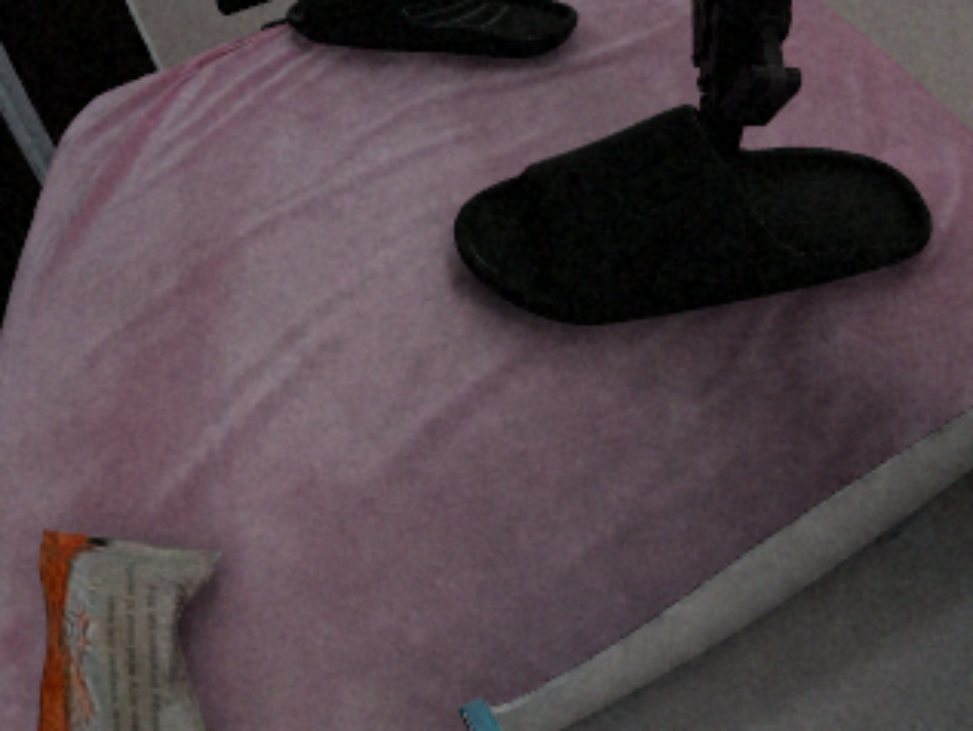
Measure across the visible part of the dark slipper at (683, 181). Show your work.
Actual size ≈ 10.6 cm
Edges: (670, 107), (707, 306)
Apparent size = √((707 − 670)² + (306 − 107)²) = 202 px
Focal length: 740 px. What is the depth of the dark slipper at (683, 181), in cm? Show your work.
Distance = focal length × actual size / apparent size = 740 × 10.6 / 202 = 38.8 cm
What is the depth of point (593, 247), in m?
0.358
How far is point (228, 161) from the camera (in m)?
0.483
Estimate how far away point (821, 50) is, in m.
0.550
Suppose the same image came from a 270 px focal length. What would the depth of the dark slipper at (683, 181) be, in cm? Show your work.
Distance = focal length × actual size / apparent size = 270 × 10.6 / 202 = 14.2 cm
